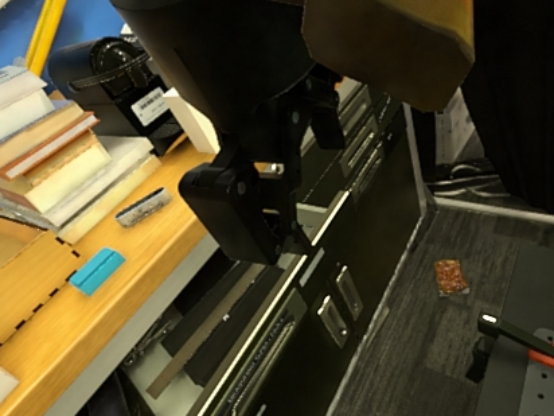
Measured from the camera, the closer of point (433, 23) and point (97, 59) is point (433, 23).
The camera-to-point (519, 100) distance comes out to 44.5 inches.
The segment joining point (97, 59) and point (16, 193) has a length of 10.1 inches.
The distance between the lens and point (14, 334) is 20.9 inches.
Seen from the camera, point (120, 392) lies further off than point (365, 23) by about 18.5 inches.
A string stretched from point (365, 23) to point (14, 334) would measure 24.2 inches.
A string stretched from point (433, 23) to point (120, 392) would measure 24.1 inches.
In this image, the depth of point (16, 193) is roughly 25.0 inches.
